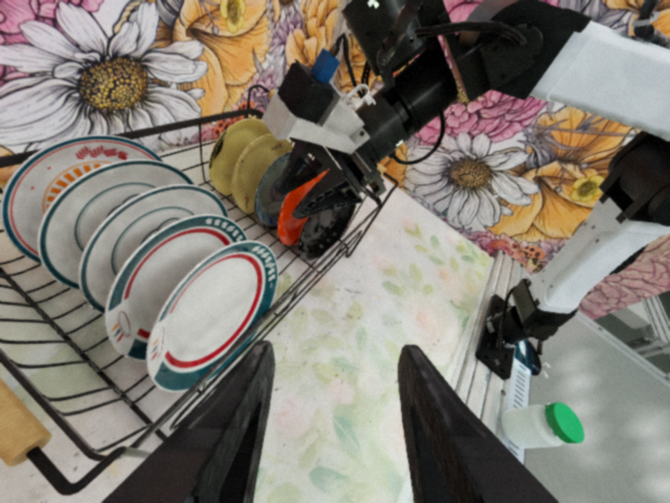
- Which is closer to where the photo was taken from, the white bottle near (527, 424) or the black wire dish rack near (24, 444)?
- The black wire dish rack.
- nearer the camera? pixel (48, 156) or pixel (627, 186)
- Pixel (48, 156).
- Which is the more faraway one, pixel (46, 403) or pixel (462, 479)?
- Pixel (46, 403).
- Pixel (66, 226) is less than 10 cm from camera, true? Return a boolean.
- False
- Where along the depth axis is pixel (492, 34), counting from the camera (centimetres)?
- 20.4 cm.
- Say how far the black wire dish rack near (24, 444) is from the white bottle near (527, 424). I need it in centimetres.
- 54.0 cm.
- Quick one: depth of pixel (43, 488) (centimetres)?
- 23.9 cm.
